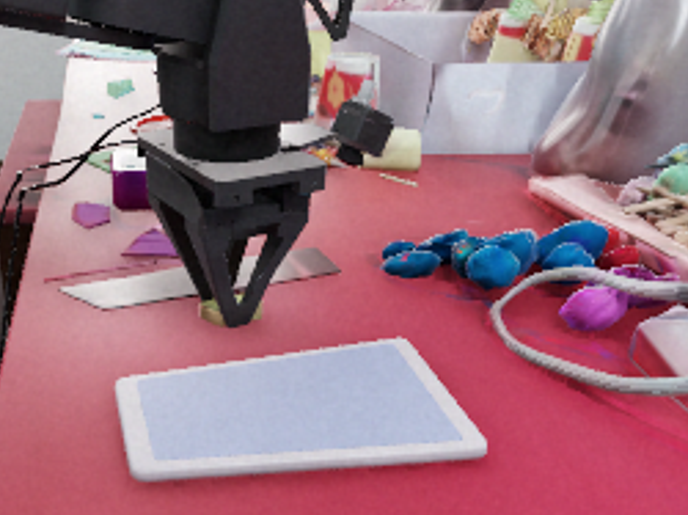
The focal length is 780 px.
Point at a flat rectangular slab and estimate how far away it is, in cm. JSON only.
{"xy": [312, 425], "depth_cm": 36.0}
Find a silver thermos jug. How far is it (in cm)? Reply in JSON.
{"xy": [612, 130], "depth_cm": 65.5}
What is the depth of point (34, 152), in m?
1.656
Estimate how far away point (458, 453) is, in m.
0.348
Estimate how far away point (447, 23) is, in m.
1.079
